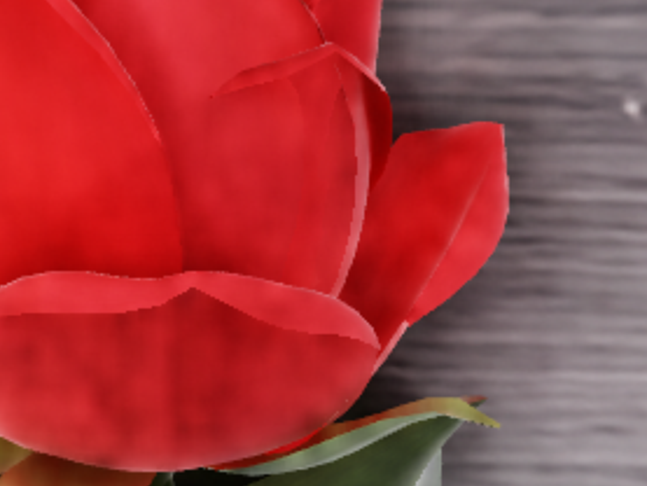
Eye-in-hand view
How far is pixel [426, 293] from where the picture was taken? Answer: Approximately 89 mm.
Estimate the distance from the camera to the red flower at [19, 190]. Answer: Approximately 67 mm.
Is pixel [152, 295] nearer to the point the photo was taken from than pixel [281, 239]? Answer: Yes.
